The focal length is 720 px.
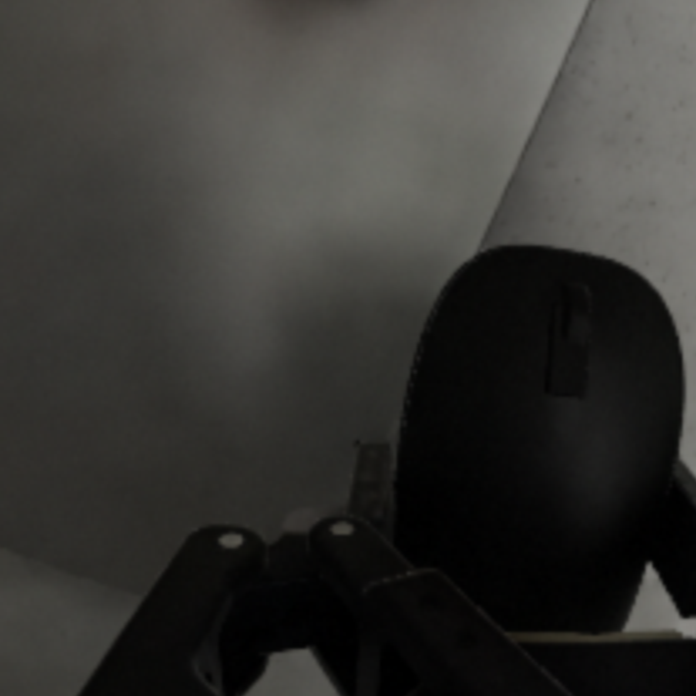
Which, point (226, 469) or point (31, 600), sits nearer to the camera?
point (226, 469)

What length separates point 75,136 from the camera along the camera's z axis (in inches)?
7.05

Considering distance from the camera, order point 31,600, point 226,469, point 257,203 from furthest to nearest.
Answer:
point 31,600 → point 226,469 → point 257,203

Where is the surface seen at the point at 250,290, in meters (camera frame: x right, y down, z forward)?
(-0.027, -0.016, 0.198)

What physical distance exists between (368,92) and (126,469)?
131mm

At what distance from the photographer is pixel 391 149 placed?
0.190 meters

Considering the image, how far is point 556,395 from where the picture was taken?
0.136 m

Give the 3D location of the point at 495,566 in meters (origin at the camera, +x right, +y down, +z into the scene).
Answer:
(0.030, 0.044, 0.139)

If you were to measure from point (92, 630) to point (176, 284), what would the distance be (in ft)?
0.496

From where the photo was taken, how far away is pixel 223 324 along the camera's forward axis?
20.0cm

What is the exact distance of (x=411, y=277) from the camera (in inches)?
7.94

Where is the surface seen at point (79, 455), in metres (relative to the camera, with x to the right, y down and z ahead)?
(-0.083, 0.032, 0.208)

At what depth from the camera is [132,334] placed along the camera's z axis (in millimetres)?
198

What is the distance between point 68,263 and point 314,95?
8.2 cm

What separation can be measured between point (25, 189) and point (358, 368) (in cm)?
10.8

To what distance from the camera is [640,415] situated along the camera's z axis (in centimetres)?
13.9

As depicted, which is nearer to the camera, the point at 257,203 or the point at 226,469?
the point at 257,203

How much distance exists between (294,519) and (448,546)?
0.033m

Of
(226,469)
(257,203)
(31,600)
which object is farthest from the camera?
(31,600)

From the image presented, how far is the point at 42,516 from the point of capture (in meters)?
0.213

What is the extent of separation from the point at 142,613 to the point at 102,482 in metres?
0.128

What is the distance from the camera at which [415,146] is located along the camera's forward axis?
19.0cm
